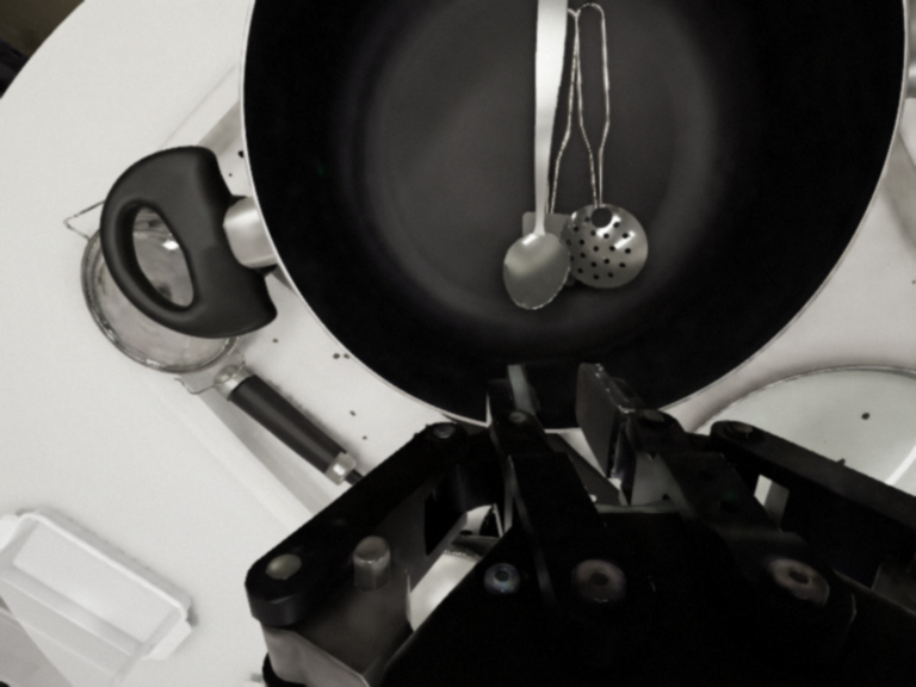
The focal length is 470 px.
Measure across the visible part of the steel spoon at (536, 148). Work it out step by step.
Actual size: about 15.3 cm
Endpoints: (536, 22), (536, 308)
Apparent size = 308 - 22 = 286 px
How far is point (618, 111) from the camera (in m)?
0.264
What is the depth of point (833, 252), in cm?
18.7
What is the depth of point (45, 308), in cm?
33.7
